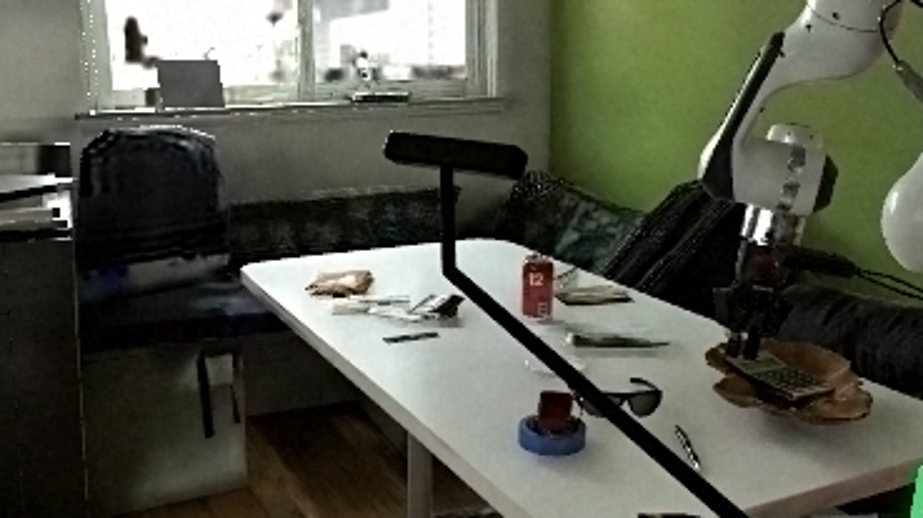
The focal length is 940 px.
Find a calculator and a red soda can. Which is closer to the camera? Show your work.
Calculator: at (796, 384), depth ≈ 146.2 cm
Red soda can: at (531, 289), depth ≈ 189.8 cm
Comparison: 146.2 < 189.8
Closer: calculator
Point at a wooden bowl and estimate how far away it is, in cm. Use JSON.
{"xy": [824, 416], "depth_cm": 131.4}
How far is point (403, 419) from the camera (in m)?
1.458
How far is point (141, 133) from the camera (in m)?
2.633
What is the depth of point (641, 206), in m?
3.062
